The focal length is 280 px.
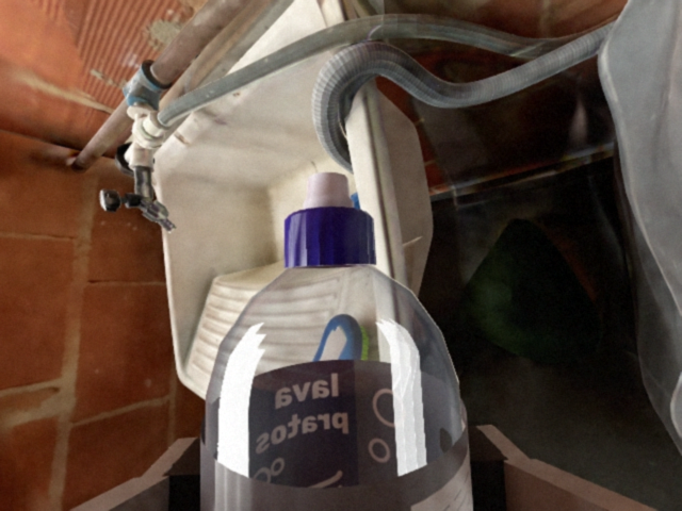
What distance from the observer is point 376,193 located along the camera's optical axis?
25.8 cm

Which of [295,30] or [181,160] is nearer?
[295,30]

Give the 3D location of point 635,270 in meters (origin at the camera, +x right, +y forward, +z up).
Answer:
(0.658, 0.618, -0.034)

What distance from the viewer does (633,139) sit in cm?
24.1

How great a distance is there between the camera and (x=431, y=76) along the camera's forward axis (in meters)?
0.26

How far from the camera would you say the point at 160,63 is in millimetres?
354

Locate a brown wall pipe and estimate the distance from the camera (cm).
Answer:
[153, 84], 36.9 cm

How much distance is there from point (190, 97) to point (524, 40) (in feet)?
1.14

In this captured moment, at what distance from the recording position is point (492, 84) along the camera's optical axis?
0.941 feet

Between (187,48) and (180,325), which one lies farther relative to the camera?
(180,325)

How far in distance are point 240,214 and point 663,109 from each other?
707mm

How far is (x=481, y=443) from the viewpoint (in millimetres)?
68

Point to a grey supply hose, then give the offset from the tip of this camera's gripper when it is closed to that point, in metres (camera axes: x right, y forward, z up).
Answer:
(404, 25), offset (0.056, 0.161, 0.257)

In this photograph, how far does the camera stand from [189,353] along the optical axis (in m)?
0.58

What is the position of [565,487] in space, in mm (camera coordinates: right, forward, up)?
(43, 53, -44)

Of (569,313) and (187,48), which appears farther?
(569,313)

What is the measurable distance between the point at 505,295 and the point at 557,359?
0.709ft

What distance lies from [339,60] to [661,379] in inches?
29.15

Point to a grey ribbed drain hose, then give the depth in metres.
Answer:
(322,108), 0.251 metres

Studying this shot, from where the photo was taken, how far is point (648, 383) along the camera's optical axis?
1.869 ft
